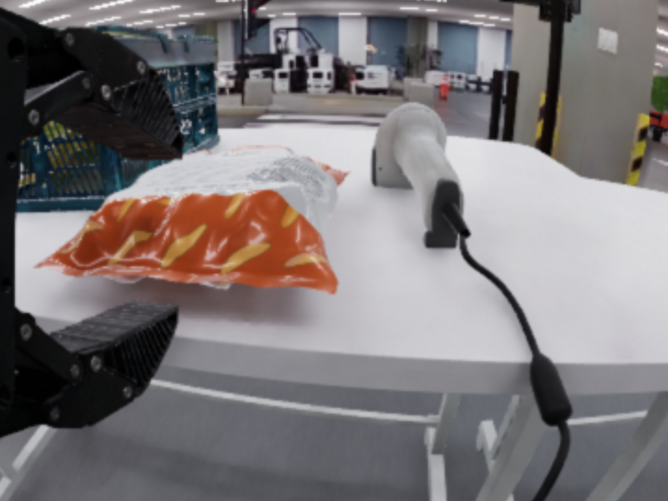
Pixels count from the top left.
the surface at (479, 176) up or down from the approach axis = up
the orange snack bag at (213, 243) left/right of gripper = right
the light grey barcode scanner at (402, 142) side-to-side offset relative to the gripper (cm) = 13 to the right
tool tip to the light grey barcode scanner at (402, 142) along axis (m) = 0.17
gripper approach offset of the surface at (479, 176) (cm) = 30
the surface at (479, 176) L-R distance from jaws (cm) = 23 to the right
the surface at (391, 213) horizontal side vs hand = right
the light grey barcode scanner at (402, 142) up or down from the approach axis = up
